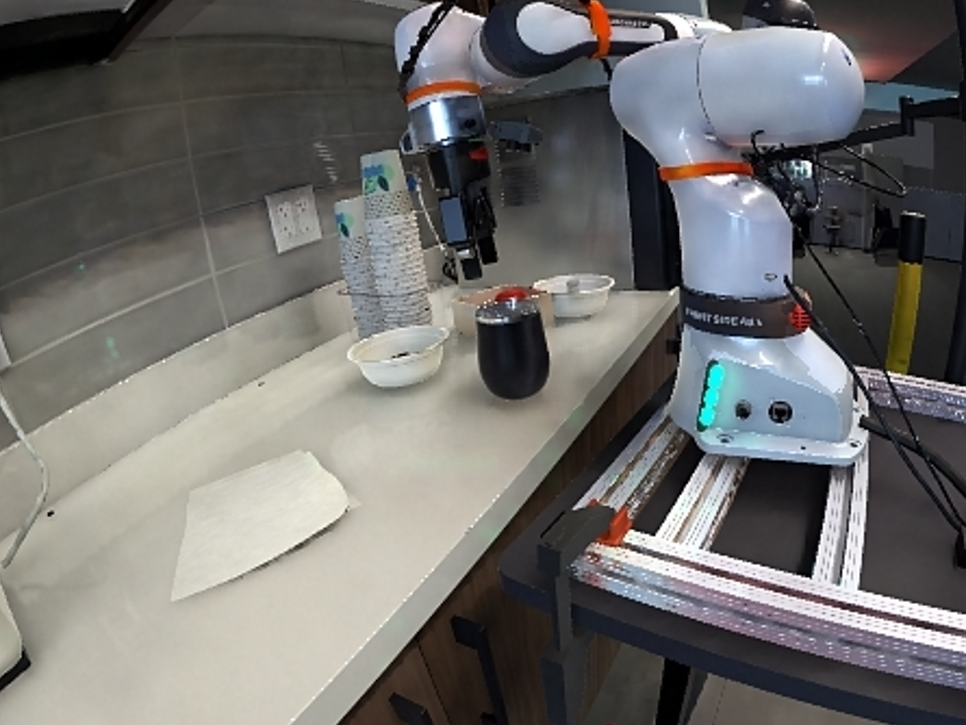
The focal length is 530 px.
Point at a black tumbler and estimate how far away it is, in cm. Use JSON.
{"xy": [517, 350], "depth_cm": 60.0}
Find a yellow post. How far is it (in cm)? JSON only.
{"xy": [912, 268], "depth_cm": 96.4}
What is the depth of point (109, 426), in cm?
62.9
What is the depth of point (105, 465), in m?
0.626
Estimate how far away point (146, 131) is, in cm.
59.5
